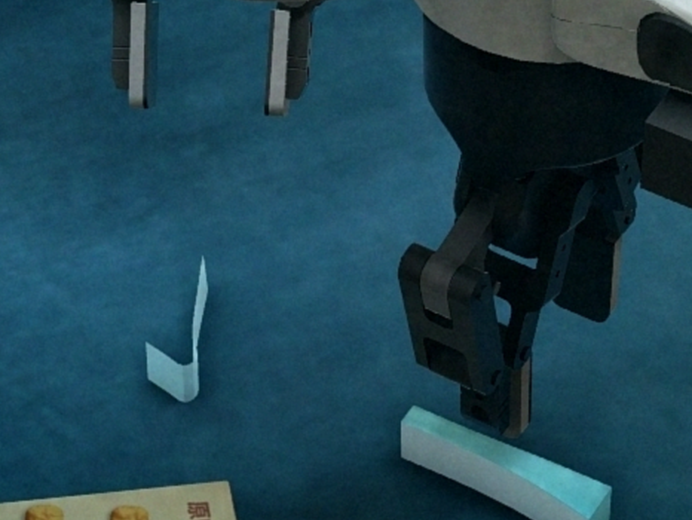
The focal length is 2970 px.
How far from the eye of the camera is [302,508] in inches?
40.12

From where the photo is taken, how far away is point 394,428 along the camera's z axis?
104.3cm

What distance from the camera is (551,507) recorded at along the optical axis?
100.0 centimetres

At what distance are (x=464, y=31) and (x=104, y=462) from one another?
0.934 feet

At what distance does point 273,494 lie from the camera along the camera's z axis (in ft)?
3.359

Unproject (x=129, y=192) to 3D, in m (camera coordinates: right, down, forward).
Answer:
(-0.082, -0.026, 1.127)

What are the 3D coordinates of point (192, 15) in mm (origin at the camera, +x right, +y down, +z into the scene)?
(-62, -98, 1196)

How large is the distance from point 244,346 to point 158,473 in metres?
0.065

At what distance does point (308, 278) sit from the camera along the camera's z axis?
1.094 m

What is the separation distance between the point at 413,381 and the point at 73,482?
0.127m

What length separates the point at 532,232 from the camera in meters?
0.876

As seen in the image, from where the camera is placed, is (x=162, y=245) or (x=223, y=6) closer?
(x=162, y=245)

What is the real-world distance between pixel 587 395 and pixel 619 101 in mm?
237

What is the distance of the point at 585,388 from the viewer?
1.054 m

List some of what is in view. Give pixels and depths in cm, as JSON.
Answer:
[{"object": "thin paper strip", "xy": [161, 367], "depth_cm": 105.1}]

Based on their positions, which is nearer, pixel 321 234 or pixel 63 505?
pixel 63 505

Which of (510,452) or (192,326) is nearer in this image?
(510,452)

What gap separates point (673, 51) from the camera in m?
0.790
